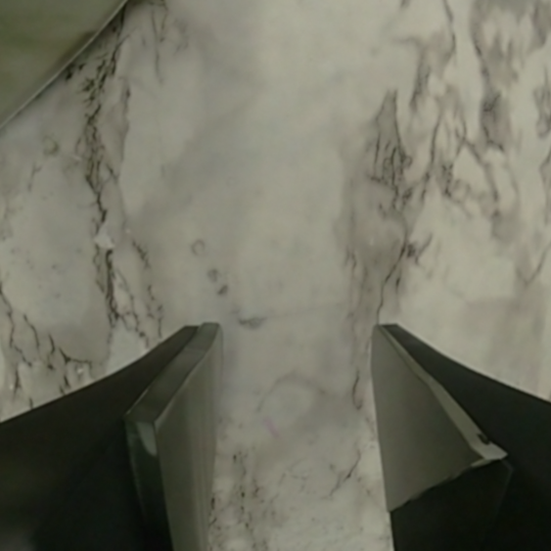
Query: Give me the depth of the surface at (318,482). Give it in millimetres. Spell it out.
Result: one hundred ninety-eight millimetres
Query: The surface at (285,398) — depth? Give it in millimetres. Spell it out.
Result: one hundred eighty-eight millimetres
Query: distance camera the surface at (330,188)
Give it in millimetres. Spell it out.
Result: one hundred seventy-five millimetres
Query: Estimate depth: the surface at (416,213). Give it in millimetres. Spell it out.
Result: one hundred eighty-two millimetres
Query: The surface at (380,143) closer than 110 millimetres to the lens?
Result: no
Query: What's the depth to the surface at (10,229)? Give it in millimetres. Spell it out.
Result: one hundred sixty-two millimetres
